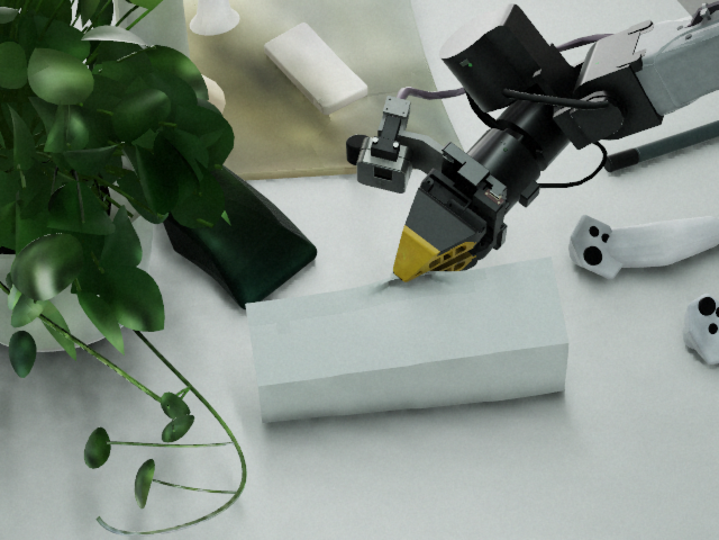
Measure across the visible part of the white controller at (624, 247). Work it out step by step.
Actual span ≈ 12.7 cm
Endpoints: (568, 247), (711, 248)
Span in pixels = sqrt((711 - 568)^2 + (248 - 247)^2) = 143 px
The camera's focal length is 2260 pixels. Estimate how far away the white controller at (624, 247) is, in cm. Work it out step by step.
Distance from the camera = focal length * actual span / span in pixels = 2260 * 12.7 / 143 = 200.7 cm
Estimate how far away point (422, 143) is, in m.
1.809
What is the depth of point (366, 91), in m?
2.167
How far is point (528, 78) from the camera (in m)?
1.793
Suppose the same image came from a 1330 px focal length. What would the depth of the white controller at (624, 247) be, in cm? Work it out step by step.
Distance from the camera = focal length * actual span / span in pixels = 1330 * 12.7 / 143 = 118.1 cm
